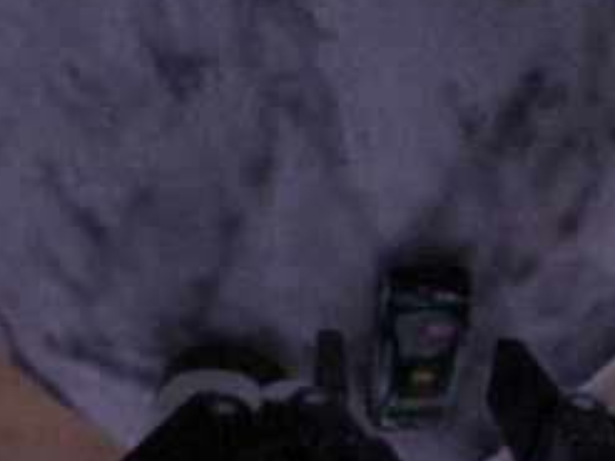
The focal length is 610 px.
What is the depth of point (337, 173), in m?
0.153
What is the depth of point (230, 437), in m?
0.108
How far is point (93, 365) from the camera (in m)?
0.206
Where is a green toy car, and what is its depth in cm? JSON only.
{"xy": [434, 340], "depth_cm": 16.3}
